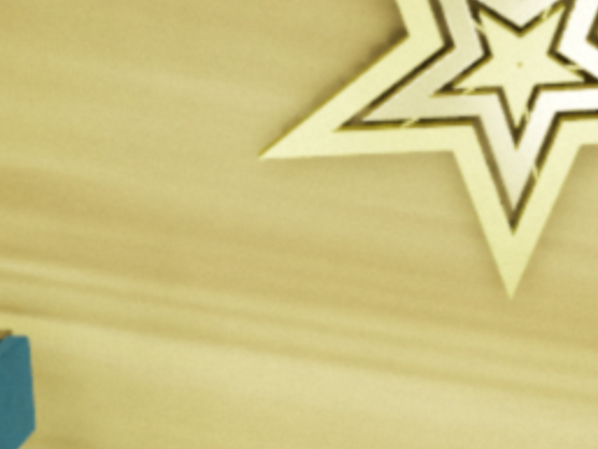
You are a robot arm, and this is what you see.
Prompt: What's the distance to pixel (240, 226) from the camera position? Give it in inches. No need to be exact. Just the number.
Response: 11

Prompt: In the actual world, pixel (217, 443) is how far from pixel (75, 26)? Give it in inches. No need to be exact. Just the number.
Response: 6

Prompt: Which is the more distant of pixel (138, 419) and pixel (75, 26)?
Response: pixel (138, 419)

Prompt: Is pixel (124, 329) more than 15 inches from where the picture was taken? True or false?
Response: false

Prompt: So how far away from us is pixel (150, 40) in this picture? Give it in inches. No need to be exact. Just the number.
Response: 10

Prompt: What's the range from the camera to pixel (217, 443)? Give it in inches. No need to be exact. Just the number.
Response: 12

